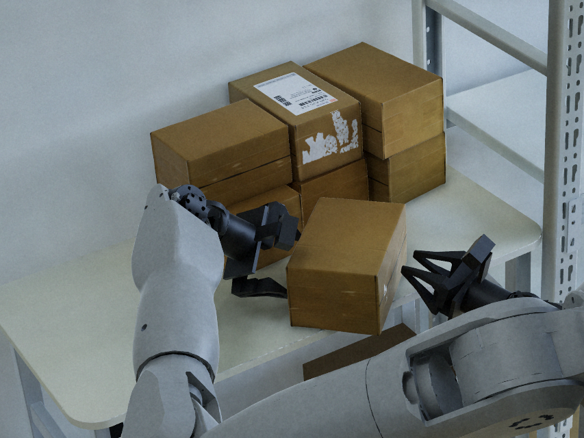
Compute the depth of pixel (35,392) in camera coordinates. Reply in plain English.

Roughly 2.23 m.

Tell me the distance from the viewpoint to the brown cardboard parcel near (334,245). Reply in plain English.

The camera is 1.98 m from the brown cardboard parcel near (334,245).

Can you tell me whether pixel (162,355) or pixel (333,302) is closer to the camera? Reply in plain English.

Pixel (162,355) is nearer the lens.

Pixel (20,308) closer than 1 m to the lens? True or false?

False.

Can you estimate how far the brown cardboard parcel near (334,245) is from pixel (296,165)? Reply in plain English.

My estimate is 0.20 m.

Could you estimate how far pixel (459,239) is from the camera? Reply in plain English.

Roughly 2.17 m from the viewpoint.

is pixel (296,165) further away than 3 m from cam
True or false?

False.

